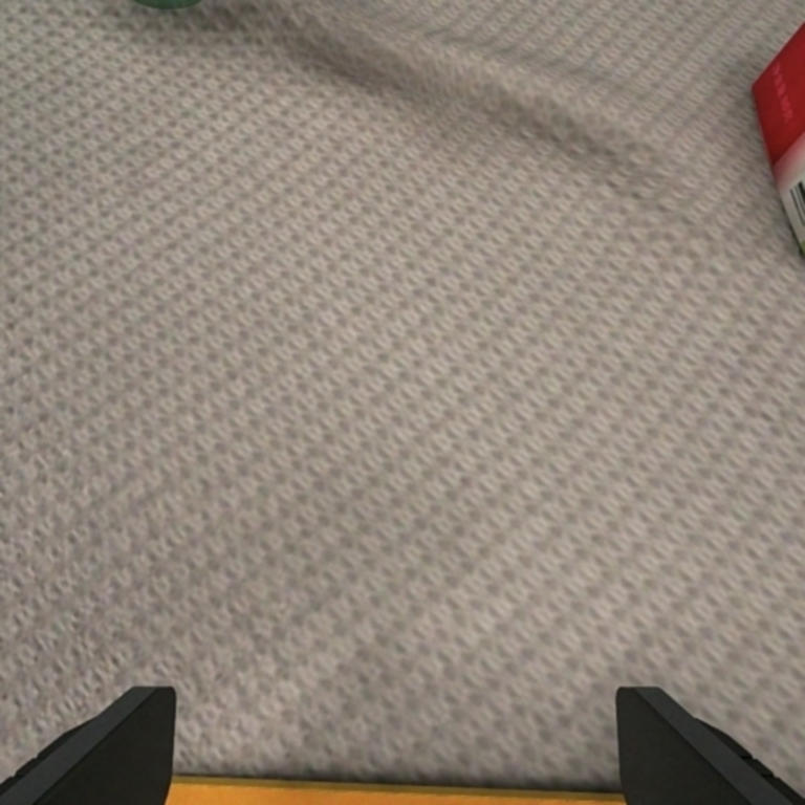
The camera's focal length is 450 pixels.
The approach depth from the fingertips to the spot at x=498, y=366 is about 8 cm.
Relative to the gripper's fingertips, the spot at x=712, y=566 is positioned 11 cm to the right, 2 cm up and 7 cm forward.
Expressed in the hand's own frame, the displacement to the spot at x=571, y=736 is 6 cm to the right, 4 cm down and 6 cm forward.
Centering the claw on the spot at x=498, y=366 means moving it 4 cm to the right and 9 cm up.
